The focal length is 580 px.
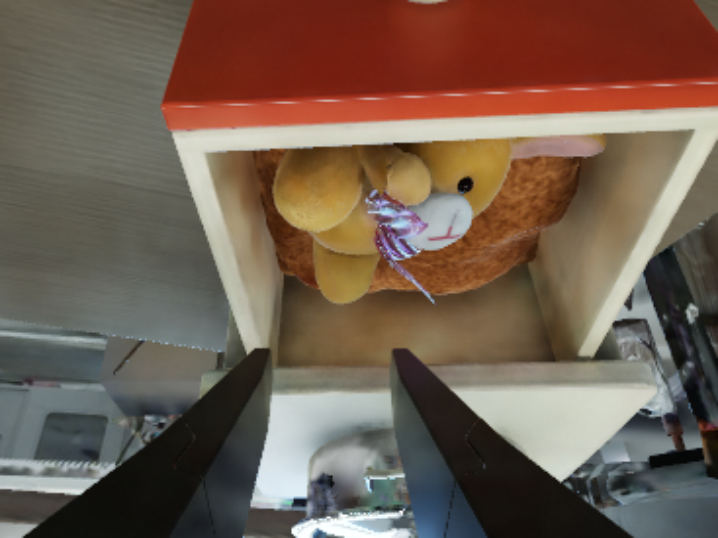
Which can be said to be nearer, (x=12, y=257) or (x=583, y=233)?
(x=583, y=233)

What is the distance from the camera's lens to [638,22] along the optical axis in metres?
0.125

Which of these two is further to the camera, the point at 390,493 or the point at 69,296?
the point at 69,296

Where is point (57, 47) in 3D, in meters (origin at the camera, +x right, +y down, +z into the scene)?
(-0.109, -0.080, 0.205)

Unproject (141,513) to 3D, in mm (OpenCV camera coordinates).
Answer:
(-30, 34, 80)

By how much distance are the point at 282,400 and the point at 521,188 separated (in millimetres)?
100

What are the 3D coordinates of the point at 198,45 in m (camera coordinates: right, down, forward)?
(-0.035, -0.049, 0.126)

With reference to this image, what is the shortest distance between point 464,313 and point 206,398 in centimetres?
13.3

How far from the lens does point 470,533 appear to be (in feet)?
0.279

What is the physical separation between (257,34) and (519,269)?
0.496ft

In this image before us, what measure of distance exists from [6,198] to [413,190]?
23.3cm

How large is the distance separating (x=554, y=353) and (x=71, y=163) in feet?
0.713

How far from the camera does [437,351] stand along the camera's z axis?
216 millimetres

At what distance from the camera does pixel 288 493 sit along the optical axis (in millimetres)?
301

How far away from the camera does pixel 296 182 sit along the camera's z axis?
12.2 cm

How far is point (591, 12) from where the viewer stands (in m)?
0.128

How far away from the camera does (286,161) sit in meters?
0.130

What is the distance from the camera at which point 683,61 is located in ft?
0.379

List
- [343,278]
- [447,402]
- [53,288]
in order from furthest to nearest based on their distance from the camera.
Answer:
[53,288]
[343,278]
[447,402]

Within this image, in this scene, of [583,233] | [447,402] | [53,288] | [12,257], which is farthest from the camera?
[53,288]

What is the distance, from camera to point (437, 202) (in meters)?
0.135
